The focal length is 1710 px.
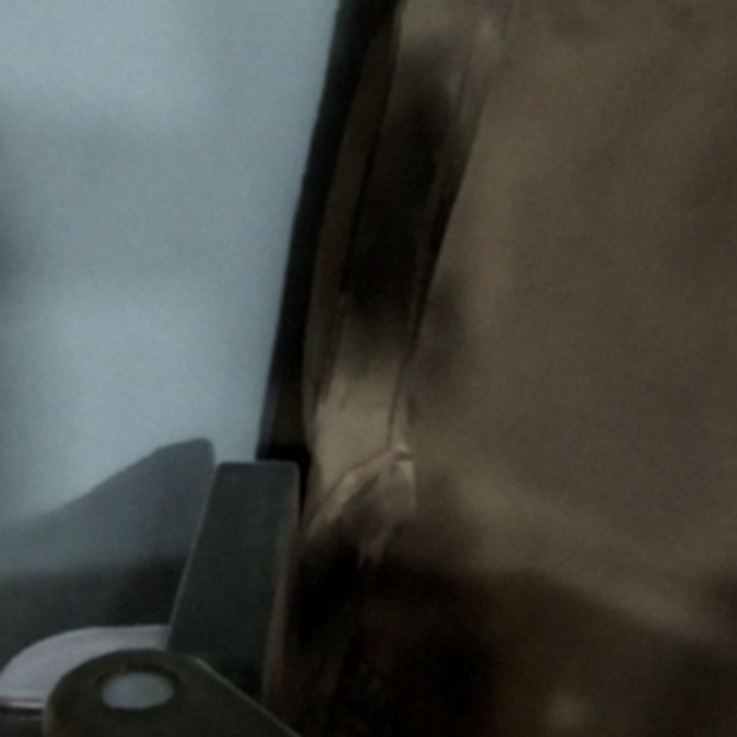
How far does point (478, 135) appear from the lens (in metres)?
0.157

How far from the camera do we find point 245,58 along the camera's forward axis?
0.155 meters

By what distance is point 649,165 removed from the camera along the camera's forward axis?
151 mm

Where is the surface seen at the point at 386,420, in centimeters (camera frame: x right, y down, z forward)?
(0.2, 0.5, 16.2)

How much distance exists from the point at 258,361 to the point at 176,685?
0.057 metres

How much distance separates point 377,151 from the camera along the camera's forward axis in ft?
0.506

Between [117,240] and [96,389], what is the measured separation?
0.013 metres

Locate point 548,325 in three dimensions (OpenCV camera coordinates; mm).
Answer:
(17, -4, 158)

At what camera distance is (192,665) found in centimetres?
11.4

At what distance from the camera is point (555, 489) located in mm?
159

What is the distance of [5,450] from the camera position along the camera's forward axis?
0.487ft

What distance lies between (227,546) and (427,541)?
0.031 m

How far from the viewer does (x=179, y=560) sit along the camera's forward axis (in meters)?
0.166

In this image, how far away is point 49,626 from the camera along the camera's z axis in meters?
0.155

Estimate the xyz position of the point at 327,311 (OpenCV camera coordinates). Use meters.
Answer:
(-0.004, -0.005, 0.161)

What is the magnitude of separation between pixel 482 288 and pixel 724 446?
0.026 metres
